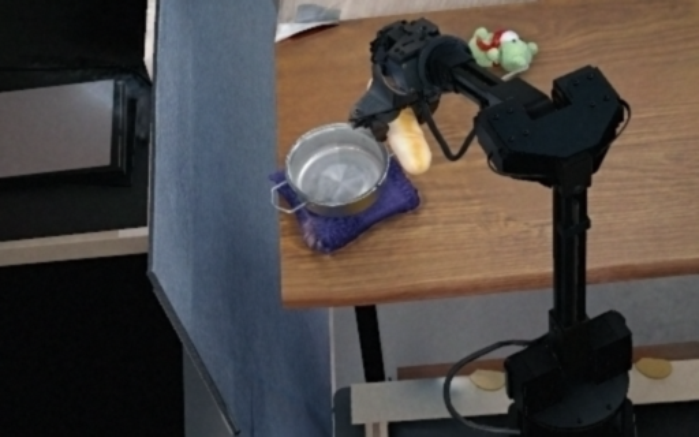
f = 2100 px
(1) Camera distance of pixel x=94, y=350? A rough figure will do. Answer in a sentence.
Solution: The distance from the camera to pixel x=94, y=350 is 2.3 m.
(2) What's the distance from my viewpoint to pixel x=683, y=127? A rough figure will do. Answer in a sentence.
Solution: Pixel x=683, y=127 appears at a camera distance of 2.0 m.
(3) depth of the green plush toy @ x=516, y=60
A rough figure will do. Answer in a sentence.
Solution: Seen from the camera, the green plush toy @ x=516, y=60 lies at a depth of 2.1 m.
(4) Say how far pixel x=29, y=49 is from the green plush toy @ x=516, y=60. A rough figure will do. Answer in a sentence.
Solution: The straight-line distance between pixel x=29, y=49 and the green plush toy @ x=516, y=60 is 0.5 m.
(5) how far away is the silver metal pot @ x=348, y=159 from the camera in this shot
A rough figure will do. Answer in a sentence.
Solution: The distance from the camera to the silver metal pot @ x=348, y=159 comes out to 2.0 m.
